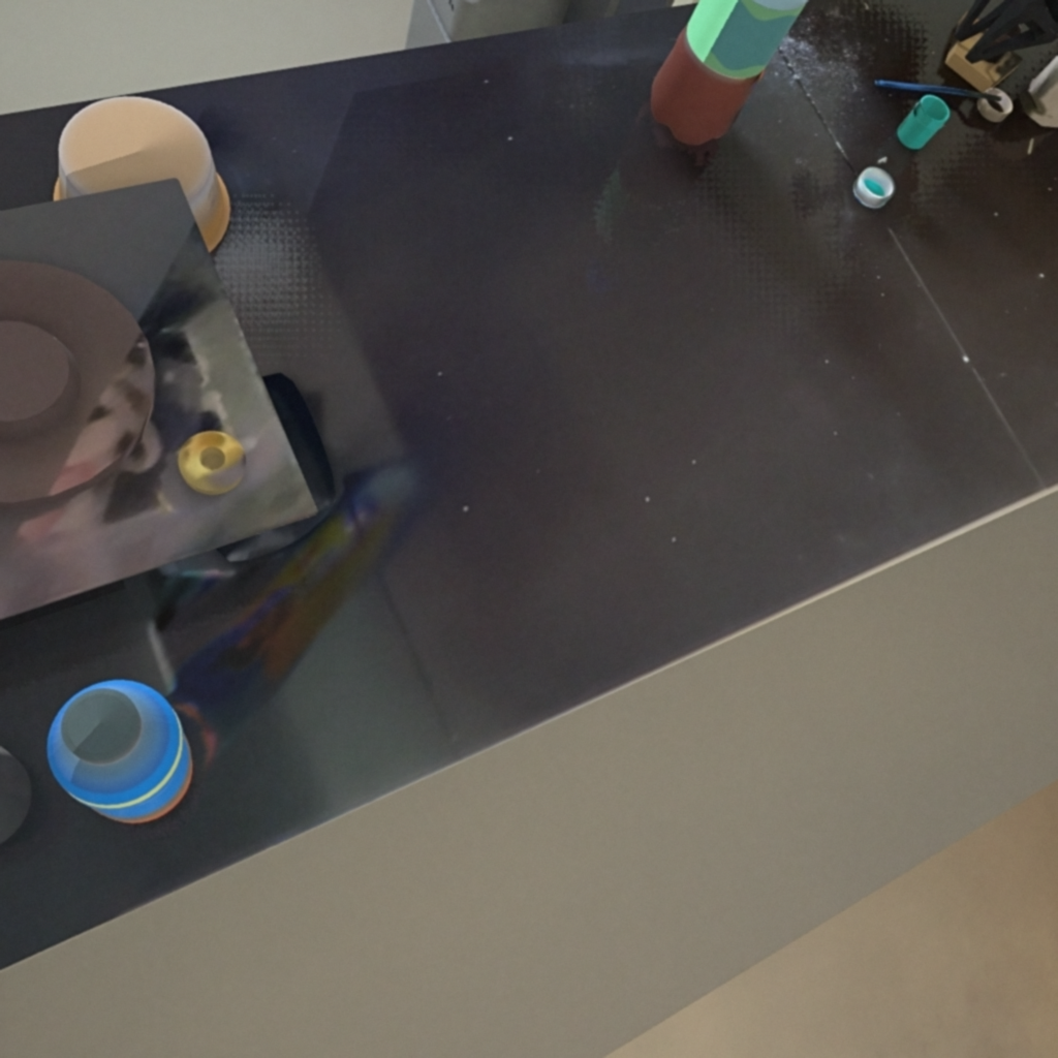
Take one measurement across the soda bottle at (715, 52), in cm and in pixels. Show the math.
Actual size: about 8.1 cm
Edge pixels: (681, 32), (759, 79)
Apparent size = sqrt((759 - 681)^2 + (79 - 32)^2) = 91 px
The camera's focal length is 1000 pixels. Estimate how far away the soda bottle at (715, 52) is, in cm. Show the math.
Depth = focal length * actual size / apparent size = 1000 * 8.1 / 91 = 89.0 cm
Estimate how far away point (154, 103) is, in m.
0.753
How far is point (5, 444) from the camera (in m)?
0.615
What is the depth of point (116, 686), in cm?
51.8
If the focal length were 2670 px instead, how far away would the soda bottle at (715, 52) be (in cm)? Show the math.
Depth = focal length * actual size / apparent size = 2670 * 8.1 / 91 = 237.7 cm
